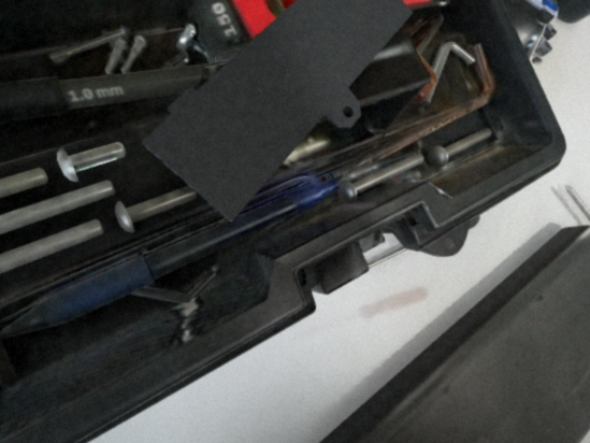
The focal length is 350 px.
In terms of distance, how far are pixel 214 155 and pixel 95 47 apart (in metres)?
0.090

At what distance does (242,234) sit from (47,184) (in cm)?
7.1

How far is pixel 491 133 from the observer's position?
0.723 feet

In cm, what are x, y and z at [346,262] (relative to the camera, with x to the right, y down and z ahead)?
(2.4, 1.9, 16.5)

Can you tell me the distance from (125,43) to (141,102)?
0.024 metres

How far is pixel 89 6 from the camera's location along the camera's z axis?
0.126 m

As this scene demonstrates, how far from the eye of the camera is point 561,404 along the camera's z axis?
11.08 inches

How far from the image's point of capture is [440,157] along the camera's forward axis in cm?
19.0

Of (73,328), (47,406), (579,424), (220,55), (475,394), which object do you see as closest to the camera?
(47,406)

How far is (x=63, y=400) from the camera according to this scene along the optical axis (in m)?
0.100

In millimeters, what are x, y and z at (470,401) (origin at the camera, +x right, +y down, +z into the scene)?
(120, 124, 249)

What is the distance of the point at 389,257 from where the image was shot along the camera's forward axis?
271 mm

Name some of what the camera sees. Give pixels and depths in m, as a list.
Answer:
- blue pen (146, 272): 0.120 m
- large brown hex key (483, 69): 0.210 m
- silver hex key (443, 55): 0.197 m
- dark grey rectangular plate (288, 73): 0.110 m

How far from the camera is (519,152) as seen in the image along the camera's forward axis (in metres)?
0.198

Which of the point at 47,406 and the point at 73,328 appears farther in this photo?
the point at 73,328

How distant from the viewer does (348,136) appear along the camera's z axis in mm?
176

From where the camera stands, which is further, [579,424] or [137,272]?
[579,424]

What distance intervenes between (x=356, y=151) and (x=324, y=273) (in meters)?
0.065
